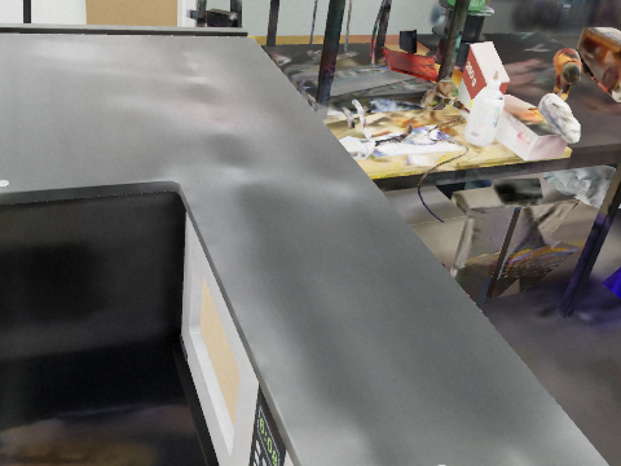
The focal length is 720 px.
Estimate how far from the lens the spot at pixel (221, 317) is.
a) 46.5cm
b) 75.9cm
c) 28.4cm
a) 46.5cm
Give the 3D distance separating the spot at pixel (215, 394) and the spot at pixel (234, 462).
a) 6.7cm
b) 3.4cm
a) 6.7cm
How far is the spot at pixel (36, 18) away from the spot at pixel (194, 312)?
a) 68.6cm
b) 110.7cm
b) 110.7cm
